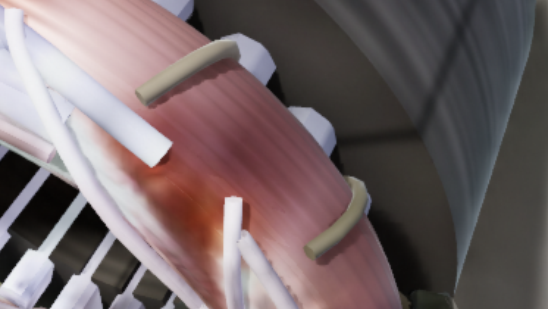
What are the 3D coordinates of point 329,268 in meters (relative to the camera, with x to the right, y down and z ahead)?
(0.005, 0.010, 0.077)

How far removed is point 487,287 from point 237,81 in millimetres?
134

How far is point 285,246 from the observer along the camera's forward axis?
74 millimetres

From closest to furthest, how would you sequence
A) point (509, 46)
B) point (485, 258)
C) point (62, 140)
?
point (62, 140), point (509, 46), point (485, 258)

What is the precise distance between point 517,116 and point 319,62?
0.343 feet

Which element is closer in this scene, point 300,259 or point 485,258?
point 300,259

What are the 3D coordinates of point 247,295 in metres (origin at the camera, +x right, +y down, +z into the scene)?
(-0.002, 0.013, 0.076)

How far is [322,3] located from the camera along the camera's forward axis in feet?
0.26

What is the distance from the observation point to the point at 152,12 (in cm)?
7.3

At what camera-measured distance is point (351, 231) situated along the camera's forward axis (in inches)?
3.10

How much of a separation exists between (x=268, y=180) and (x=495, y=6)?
5.0cm

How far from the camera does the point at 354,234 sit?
7.9cm

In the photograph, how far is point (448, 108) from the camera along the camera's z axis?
9.3cm

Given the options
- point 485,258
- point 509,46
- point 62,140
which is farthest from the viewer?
point 485,258

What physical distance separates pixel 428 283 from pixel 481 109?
2.3cm

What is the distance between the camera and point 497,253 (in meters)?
0.19

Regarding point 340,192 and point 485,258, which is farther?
point 485,258

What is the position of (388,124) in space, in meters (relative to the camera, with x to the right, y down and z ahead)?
(0.012, -0.003, 0.088)

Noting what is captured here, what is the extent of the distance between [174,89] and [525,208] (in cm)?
13.2

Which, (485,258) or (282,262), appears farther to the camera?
(485,258)

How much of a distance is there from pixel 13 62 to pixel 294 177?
0.084 ft

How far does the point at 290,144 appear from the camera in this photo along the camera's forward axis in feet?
0.25

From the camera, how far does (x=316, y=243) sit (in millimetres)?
74
